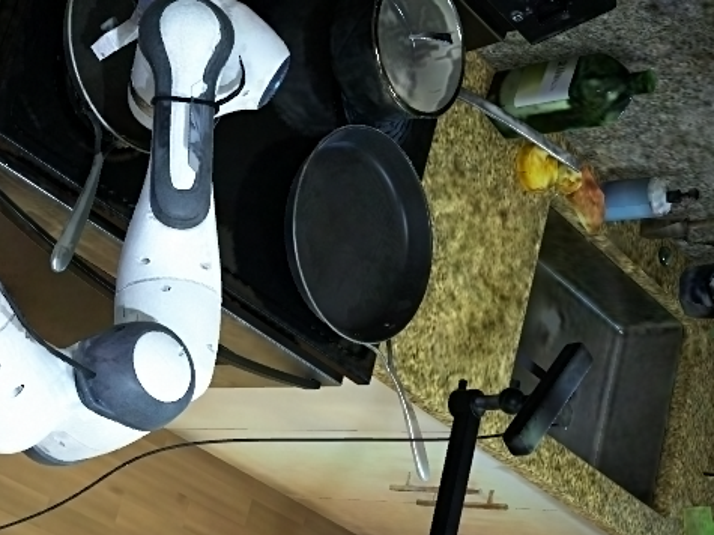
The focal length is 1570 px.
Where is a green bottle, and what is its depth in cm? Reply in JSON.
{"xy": [582, 84], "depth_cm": 249.9}
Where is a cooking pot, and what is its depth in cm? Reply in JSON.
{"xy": [350, 48], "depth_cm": 221.3}
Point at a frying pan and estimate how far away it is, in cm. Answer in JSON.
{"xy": [344, 190], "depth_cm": 225.8}
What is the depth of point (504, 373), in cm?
264.2
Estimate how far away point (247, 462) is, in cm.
326.2
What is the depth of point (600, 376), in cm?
320.6
